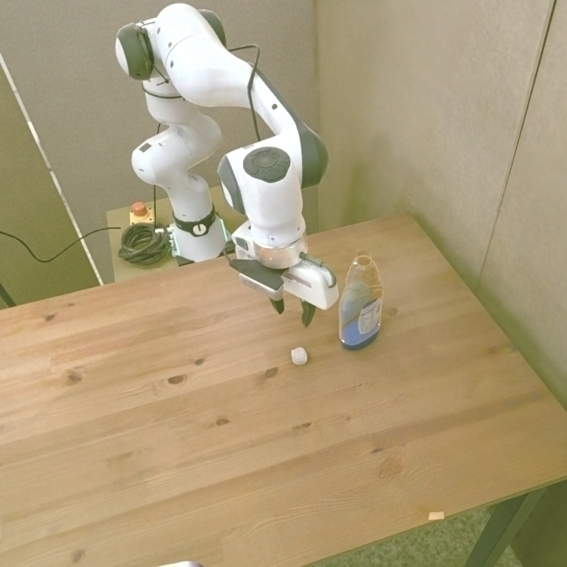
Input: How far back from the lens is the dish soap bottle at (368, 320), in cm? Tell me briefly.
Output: Approximately 101.7 cm.
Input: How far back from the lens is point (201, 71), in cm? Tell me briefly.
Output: Approximately 86.9 cm.
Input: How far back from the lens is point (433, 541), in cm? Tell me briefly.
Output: Approximately 148.9 cm.
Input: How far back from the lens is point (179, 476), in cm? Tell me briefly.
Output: Approximately 90.3 cm.
